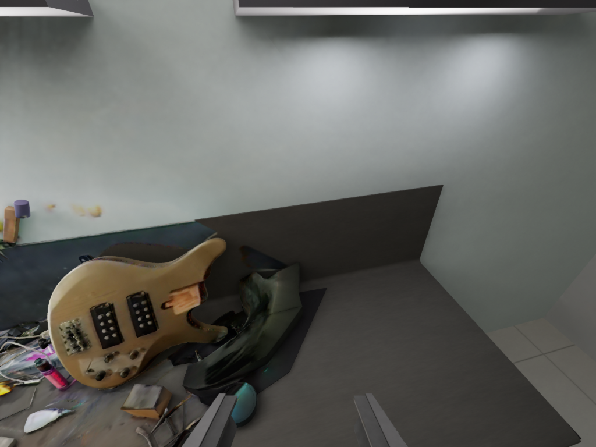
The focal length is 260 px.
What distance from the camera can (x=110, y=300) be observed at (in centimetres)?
64.5

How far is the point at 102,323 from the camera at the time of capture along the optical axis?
63.6 centimetres

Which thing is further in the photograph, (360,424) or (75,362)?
(75,362)

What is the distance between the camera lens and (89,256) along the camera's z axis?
693 mm

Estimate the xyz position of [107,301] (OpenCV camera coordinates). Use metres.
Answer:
(-0.463, 0.189, 0.643)

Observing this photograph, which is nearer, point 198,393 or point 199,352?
point 198,393

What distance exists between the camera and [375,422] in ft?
0.471

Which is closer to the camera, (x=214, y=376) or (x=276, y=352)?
(x=214, y=376)

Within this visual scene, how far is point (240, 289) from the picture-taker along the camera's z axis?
851 millimetres

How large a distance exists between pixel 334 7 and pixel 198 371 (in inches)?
32.14

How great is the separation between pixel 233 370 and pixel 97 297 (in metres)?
0.374

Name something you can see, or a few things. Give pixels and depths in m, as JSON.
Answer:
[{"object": "wooden block", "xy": [142, 404], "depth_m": 0.595}, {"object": "white glue bottle", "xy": [49, 414], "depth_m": 0.616}, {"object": "dark grey flat sheet", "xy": [311, 305], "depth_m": 0.872}, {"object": "dark green cover", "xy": [273, 307], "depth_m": 0.788}]

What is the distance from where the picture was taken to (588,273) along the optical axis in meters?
1.416

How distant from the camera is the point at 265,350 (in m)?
0.706

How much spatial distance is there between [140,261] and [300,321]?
0.486 metres

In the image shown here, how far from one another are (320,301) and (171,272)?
472 millimetres

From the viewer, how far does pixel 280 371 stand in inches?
27.61

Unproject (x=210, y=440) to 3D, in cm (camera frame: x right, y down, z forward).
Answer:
(-4.3, 10.7, 13.0)
